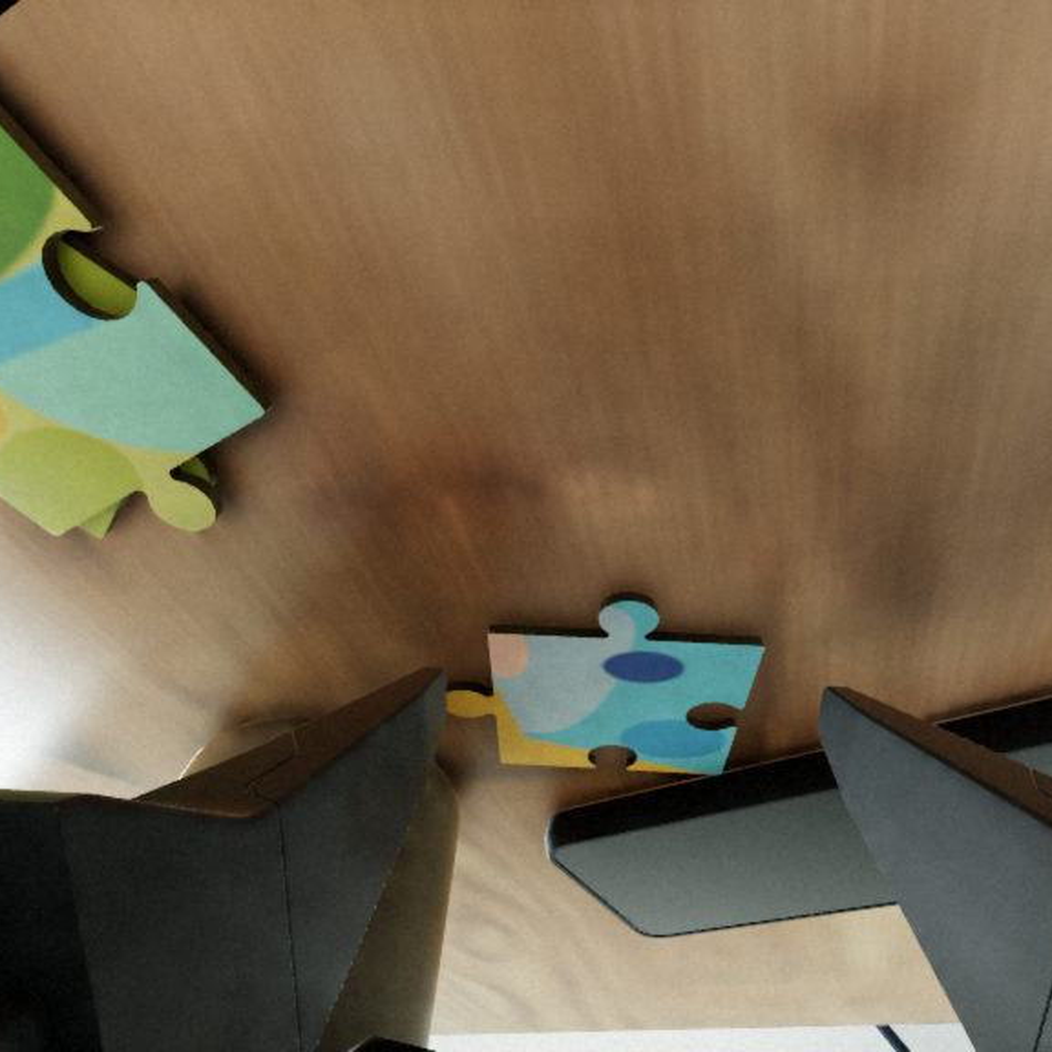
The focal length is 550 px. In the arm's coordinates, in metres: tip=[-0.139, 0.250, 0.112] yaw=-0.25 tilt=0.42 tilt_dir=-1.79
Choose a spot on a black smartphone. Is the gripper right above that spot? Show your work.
Black smartphone: pixel (778, 861)
Where the gripper would land: (628, 656)
Error right in the picture ~ 0.049 m
Error up in the picture ~ -0.076 m
Picture right, in the arm's axes = (cos(yaw), sin(yaw)) = (cos(-0.25), sin(-0.25)) = (0.969, -0.247)
Picture up, in the arm's axes = (-sin(yaw), cos(yaw)) = (0.247, 0.969)
Move = error right * picture right + error up * picture up = 0.049 * (0.969, -0.247) + (-0.076) * (0.247, 0.969) = (0.029, -0.086) m
Target = tip + move = (-0.139, 0.250) + (0.029, -0.086) = (-0.110, 0.164) m
Distance to move = sqrt(0.029**2 + (-0.086)**2) = 0.091 m
Lined up (within 0.02 m)? 0.091 >= 0.02, so no
